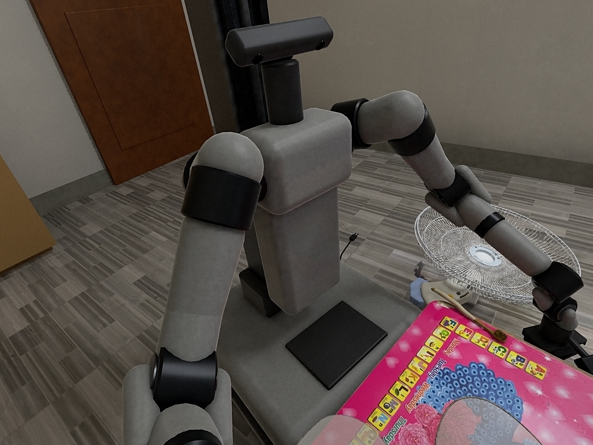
* **more remote of the surface at column 223, row 98 and the white wire fan guard at pixel column 519, row 302:** white wire fan guard at pixel column 519, row 302
* **the small brush at pixel column 496, row 333 camera depth (centimetres):** 64.4
* **the surface at column 432, row 279 camera distance (centimetres):** 119.2
* **the surface at column 6, row 173 depth (from camera) (centimetres):** 134.7
